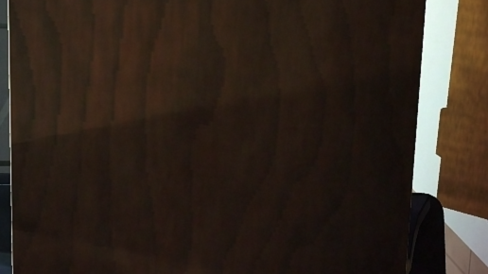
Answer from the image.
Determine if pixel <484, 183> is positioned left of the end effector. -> no
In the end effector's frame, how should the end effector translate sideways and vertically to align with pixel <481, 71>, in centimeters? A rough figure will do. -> You'd move 13 cm to the right and 6 cm down.
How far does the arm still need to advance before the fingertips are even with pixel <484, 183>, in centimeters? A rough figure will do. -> 21 cm forward.
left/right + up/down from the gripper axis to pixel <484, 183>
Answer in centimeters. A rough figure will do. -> The in-plane displacement from the gripper axis to pixel <484, 183> amounts to 14 cm to the right and 10 cm down.
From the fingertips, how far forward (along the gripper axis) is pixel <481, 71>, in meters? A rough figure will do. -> Looks like 0.22 m.
